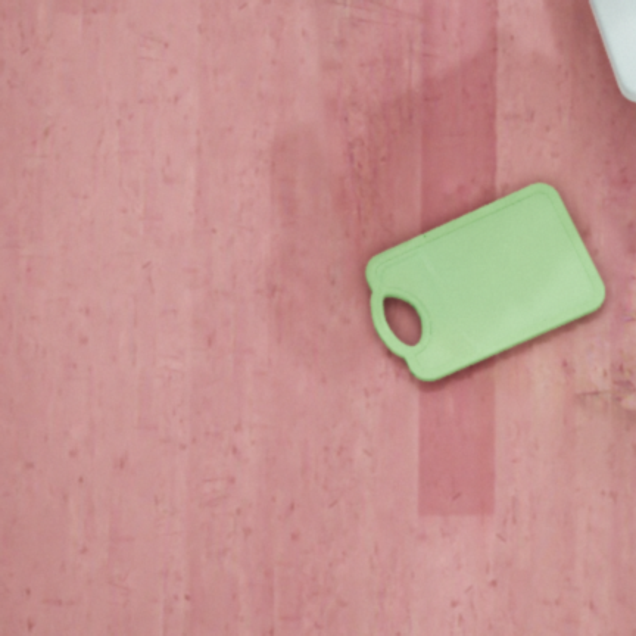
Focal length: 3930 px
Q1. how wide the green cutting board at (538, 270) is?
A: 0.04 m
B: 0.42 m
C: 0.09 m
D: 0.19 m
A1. C

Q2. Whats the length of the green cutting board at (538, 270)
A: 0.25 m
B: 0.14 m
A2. B

